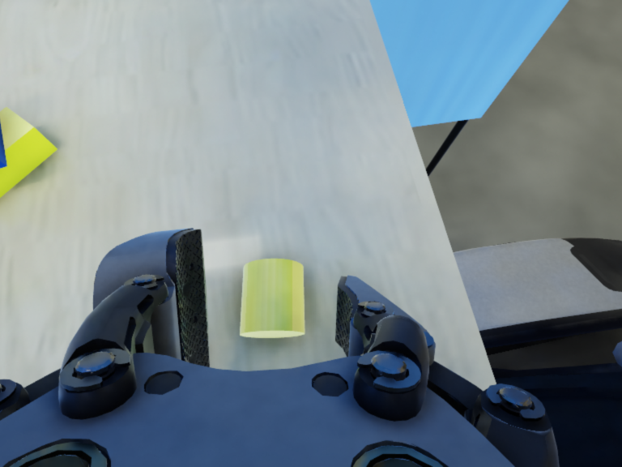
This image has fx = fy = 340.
1. Estimate depth: the point at 589,202. Reply in plain English.
Seen from the camera, the point at 589,202 lies at a depth of 42.1 inches.
2. I need the actual distance from the yellow rectangular block at 27,140 to the point at 589,202, not the on-screen one. Reply in plain English.
The real-world distance between the yellow rectangular block at 27,140 and the point at 589,202 is approximately 52.8 inches.
3. From the viewpoint of this shot, is the point at 551,101 under 76 inches away? Answer yes or no.
Yes
4. What is the distance between the camera and the point at 595,398? Reply in plain English.
The camera sees the point at 595,398 at a depth of 18.9 inches.
